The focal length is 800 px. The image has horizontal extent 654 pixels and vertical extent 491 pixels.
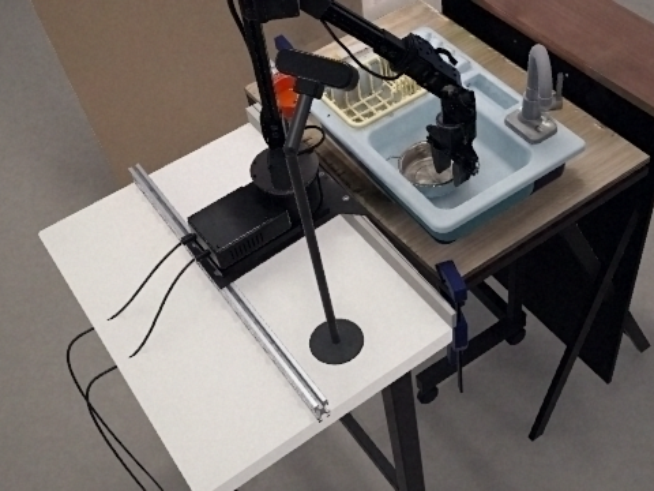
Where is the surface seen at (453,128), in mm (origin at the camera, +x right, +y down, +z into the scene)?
(170, -157, 1079)

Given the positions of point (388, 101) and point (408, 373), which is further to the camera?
point (388, 101)

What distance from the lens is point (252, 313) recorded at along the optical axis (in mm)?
1100

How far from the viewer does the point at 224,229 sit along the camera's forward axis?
44.46 inches

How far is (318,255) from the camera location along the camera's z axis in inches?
37.17

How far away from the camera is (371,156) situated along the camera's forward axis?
1.19m

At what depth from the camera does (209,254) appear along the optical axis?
1.13 m

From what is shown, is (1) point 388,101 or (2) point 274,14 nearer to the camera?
(2) point 274,14

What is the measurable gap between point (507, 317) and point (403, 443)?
0.68 meters

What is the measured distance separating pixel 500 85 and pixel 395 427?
0.55 m

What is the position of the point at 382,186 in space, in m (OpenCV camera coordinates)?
(0.084, -0.091, 1.229)

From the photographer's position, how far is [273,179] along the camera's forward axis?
1098 mm

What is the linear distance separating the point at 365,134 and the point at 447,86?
0.718 feet

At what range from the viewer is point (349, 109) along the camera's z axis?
4.375 ft

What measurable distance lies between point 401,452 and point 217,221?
1.523 feet

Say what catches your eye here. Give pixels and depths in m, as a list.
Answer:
- pale yellow dish rack (379, 116): 1.231 m
- grey faucet (548, 102): 1.062 m

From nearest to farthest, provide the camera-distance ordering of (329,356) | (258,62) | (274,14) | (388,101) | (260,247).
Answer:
(274,14), (258,62), (329,356), (260,247), (388,101)

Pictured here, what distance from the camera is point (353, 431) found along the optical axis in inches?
61.60
